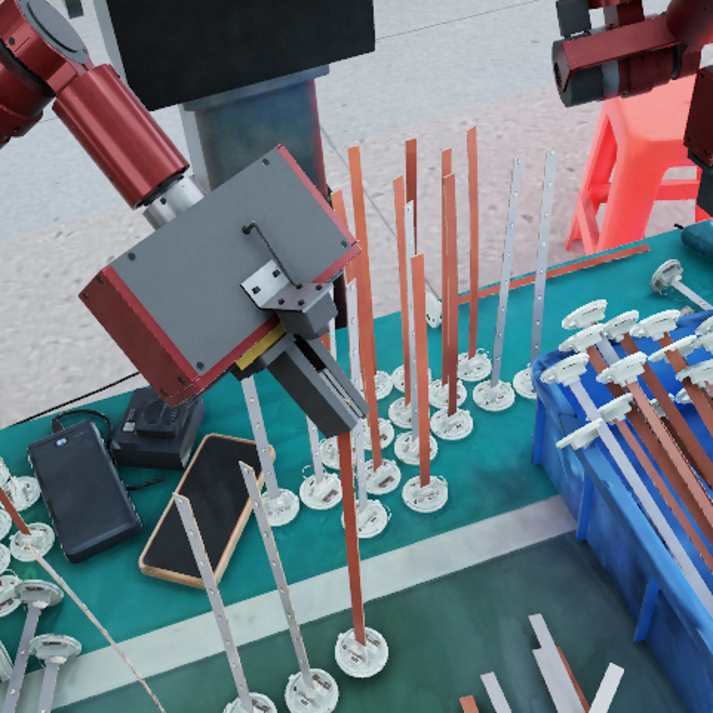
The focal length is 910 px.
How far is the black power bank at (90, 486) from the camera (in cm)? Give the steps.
Real size ≈ 7.4 cm
Endpoints: (46, 506), (119, 475)
Size in pixels = √((119 − 46)² + (506 − 475)²) = 79 px
Depth = focal length × real size ÷ size in pixels = 910 × 7.4 ÷ 79 = 85.2 cm
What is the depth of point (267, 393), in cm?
97.4
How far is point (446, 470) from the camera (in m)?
0.871
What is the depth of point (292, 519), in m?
0.848
